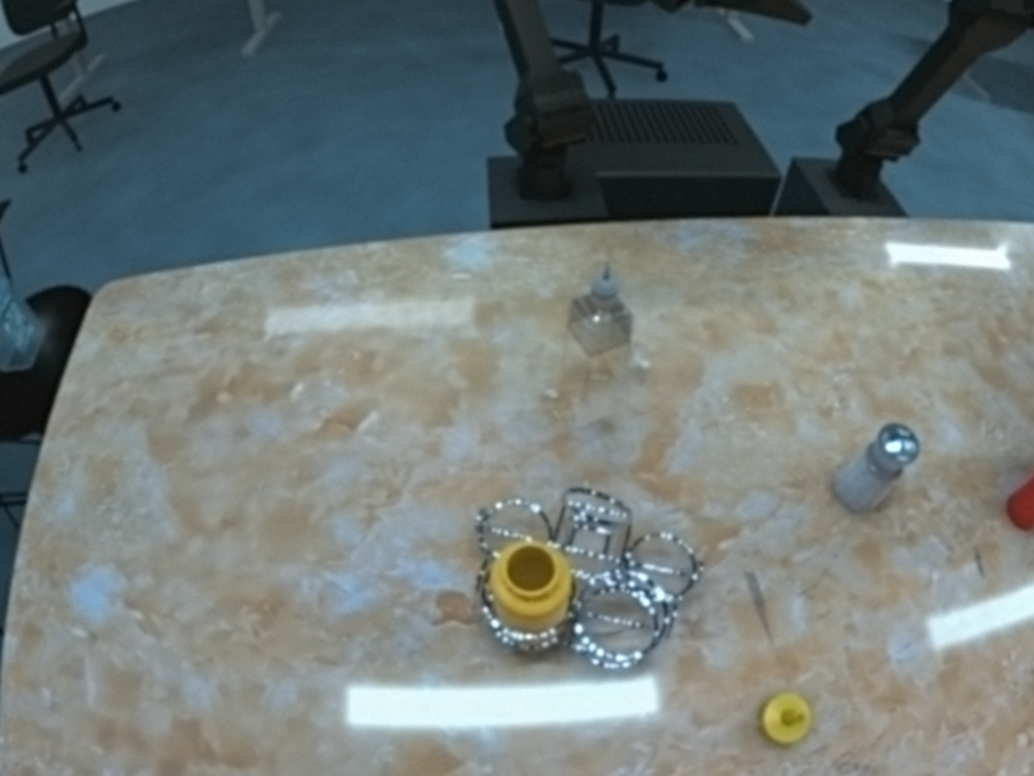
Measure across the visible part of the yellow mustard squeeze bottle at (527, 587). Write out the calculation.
True span ≈ 4.4 cm
Opposite edges: (491, 587), (570, 587)
Apparent span = 570 - 491 = 79 px
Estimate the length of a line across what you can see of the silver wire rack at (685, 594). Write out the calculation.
True span ≈ 15.0 cm
Opposite edges: (479, 551), (686, 598)
Apparent span = sqrt((686 - 479)^2 + (598 - 551)^2) = 212 px
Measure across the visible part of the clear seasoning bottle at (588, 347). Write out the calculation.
True span ≈ 5.7 cm
Opposite edges: (563, 344), (628, 352)
Apparent span = sqrt((628 - 563)^2 + (352 - 344)^2) = 65 px
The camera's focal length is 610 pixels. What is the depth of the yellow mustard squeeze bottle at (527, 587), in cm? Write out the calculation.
Depth = focal length * true span / apparent span = 610 * 4.4 / 79 = 34.0 cm
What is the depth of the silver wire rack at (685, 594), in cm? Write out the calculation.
Depth = focal length * true span / apparent span = 610 * 15.0 / 212 = 43.2 cm
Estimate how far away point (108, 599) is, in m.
0.380
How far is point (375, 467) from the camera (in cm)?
48.7
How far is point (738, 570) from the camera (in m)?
0.453
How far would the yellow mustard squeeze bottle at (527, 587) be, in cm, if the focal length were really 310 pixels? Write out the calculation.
Depth = focal length * true span / apparent span = 310 * 4.4 / 79 = 17.3 cm
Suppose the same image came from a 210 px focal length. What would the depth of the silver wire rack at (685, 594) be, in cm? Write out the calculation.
Depth = focal length * true span / apparent span = 210 * 15.0 / 212 = 14.9 cm
